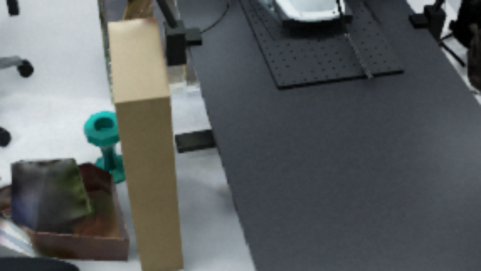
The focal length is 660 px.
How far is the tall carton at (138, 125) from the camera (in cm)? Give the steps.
True size ≈ 12.0 cm
Endpoints: (118, 128), (171, 122)
Apparent size = √((171 − 118)² + (128 − 122)²) = 53 px
Distance = focal length × true size / apparent size = 660 × 12.0 / 53 = 149.4 cm
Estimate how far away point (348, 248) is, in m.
1.16
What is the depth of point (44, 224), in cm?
194.3
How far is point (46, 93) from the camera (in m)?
2.35
